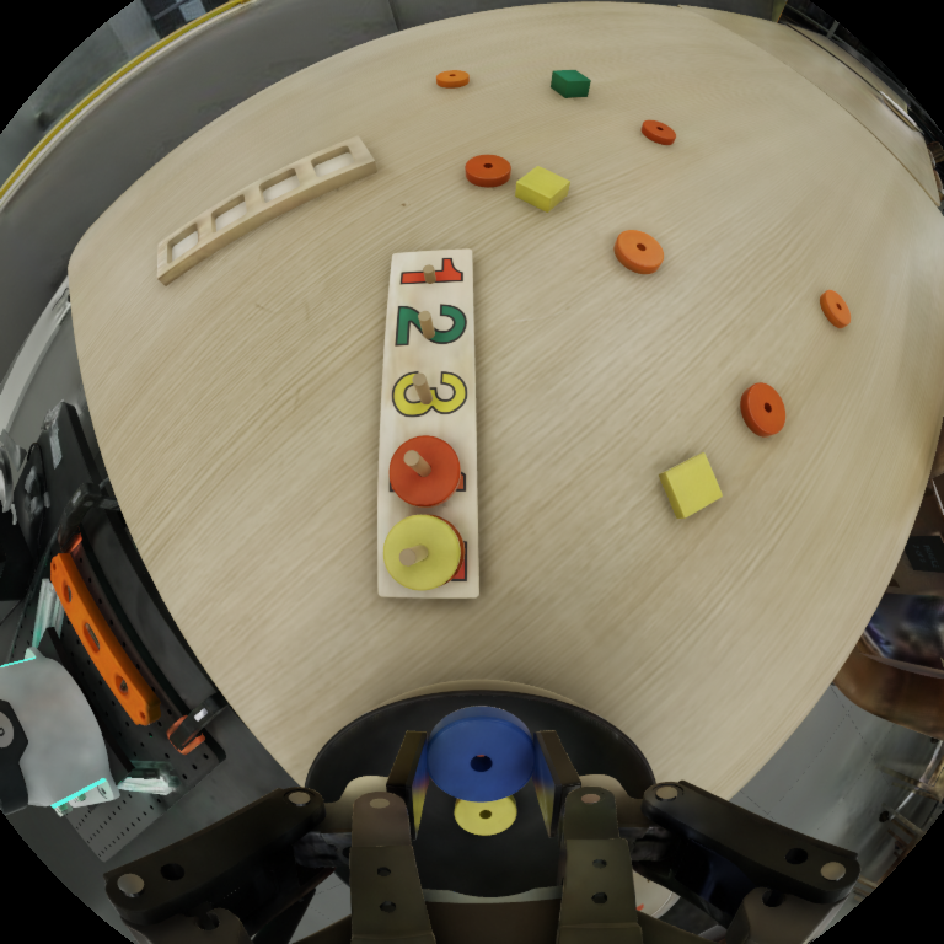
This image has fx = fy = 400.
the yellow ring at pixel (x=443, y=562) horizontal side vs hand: left
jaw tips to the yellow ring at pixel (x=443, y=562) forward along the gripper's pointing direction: 5.8 cm
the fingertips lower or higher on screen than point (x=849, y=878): higher
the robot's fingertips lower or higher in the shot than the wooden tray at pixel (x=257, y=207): lower
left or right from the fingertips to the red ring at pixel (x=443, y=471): left
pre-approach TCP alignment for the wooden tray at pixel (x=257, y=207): 18.2 cm to the left / 33.4 cm up
